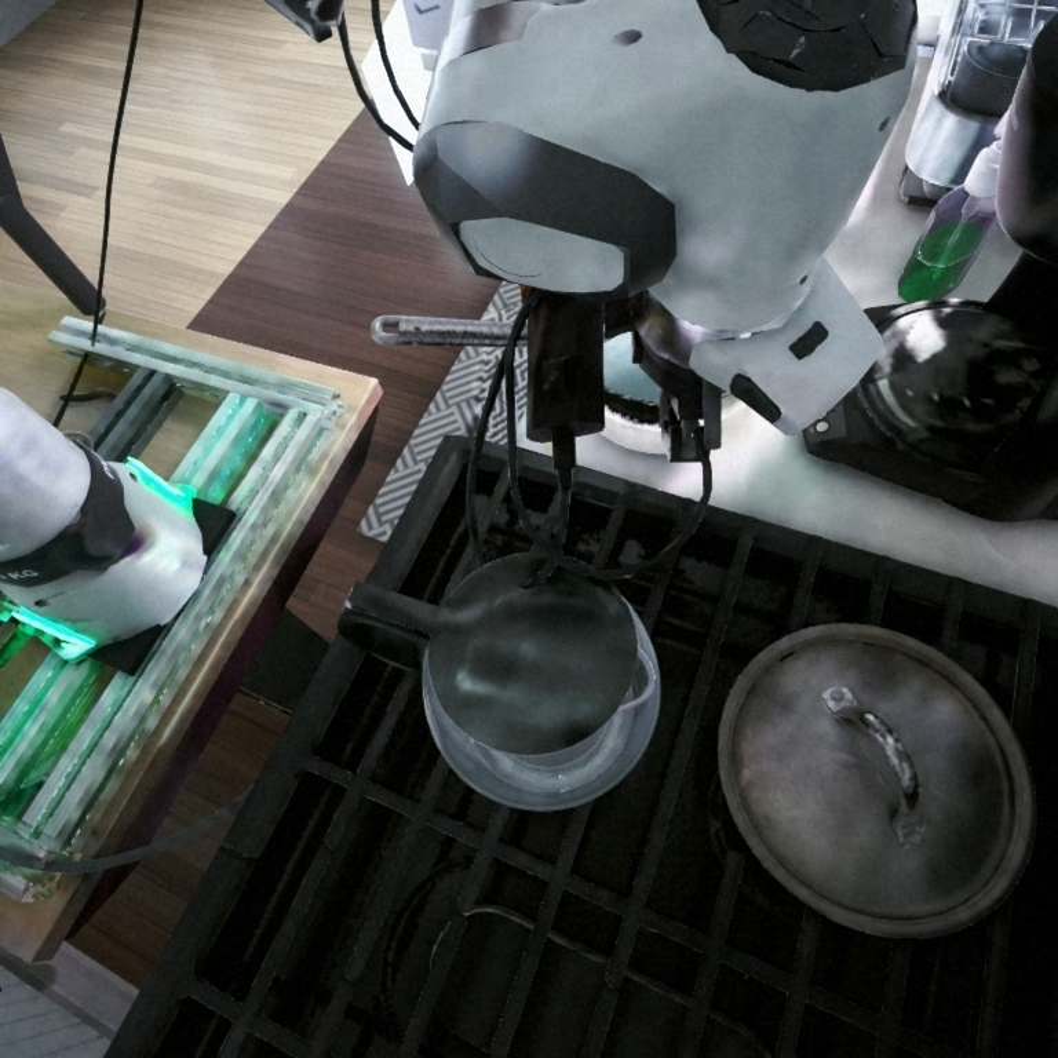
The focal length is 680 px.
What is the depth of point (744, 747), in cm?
46.3
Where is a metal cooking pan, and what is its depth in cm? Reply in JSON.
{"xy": [474, 332], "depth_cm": 56.5}
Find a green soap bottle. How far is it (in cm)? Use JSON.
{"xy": [926, 270], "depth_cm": 62.1}
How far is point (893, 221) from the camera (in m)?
0.715
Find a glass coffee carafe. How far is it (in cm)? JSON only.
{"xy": [580, 785], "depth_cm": 37.6}
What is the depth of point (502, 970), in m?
0.448
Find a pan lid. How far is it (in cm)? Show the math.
Pixel: (857, 796)
Endpoints: (777, 881), (976, 682)
Apparent size = sqrt((976 - 777)**2 + (881 - 682)**2) = 281 px
Real size ~ 19.3 cm
Distance = focal length * real size / apparent size = 680 * 19.3 / 281 = 46.7 cm
